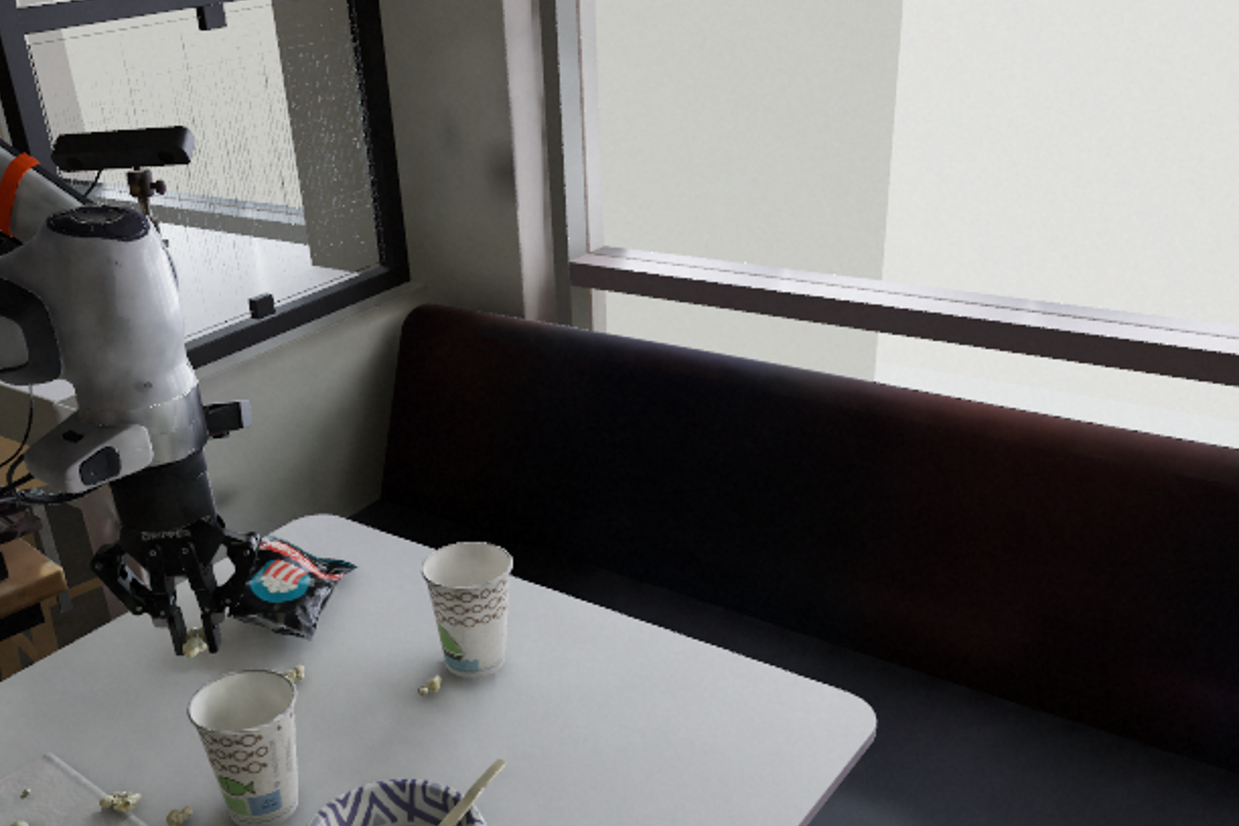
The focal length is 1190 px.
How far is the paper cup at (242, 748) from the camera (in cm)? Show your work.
Real size ≈ 7.4 cm
Opposite edges: (205, 750), (295, 747)
Size in pixels = sqrt((295 - 205)^2 + (750 - 747)^2) = 90 px
Depth = focal length * real size / size in pixels = 1190 * 7.4 / 90 = 97.8 cm
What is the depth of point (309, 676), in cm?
120.2
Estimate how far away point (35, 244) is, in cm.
82.6
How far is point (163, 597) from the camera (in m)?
0.951
